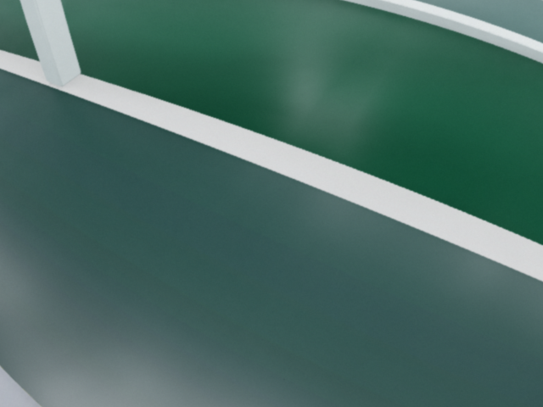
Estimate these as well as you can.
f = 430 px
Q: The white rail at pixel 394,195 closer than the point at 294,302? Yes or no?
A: No
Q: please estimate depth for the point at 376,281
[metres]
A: 0.338 metres
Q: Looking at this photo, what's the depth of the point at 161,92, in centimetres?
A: 54.9 centimetres
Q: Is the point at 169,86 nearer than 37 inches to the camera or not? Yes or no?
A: Yes
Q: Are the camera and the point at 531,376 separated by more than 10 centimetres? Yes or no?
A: Yes
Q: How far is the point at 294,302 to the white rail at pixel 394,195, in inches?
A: 5.8 inches
